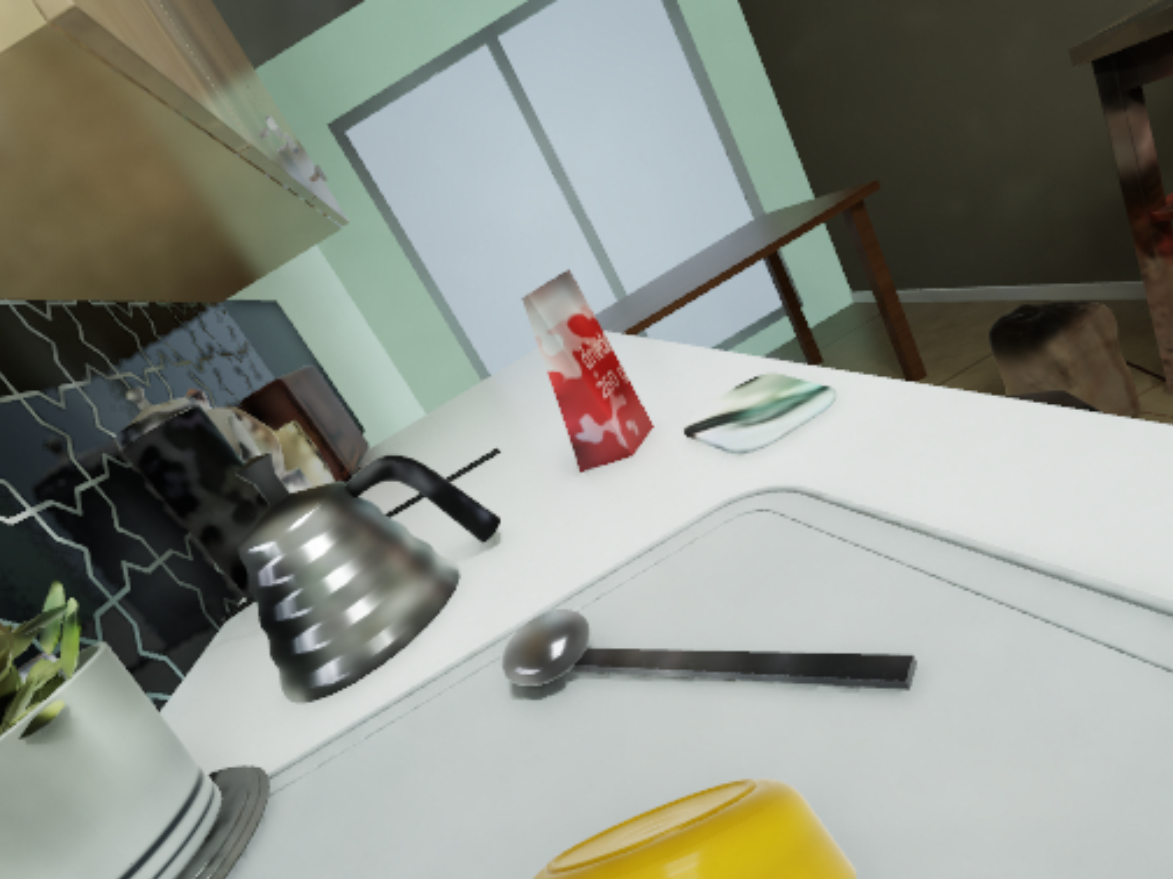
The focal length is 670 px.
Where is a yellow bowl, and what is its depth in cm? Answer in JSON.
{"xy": [759, 856], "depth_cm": 13.0}
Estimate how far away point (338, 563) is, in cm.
45.6
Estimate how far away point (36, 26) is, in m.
0.397
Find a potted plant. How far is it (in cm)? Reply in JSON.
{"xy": [3, 817], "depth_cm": 27.9}
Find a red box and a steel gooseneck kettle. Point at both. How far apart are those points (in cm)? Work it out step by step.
Red box: at (583, 349), depth ~ 52.9 cm
Steel gooseneck kettle: at (366, 596), depth ~ 45.6 cm
Gap across the image ~ 23.9 cm
Depth gap = 52.9 - 45.6 = 7.3 cm
Straight-line distance = sqrt(gap across the image**2 + depth gap**2) = sqrt(23.9**2 + 7.3**2) = 25.0 cm
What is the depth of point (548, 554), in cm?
46.5
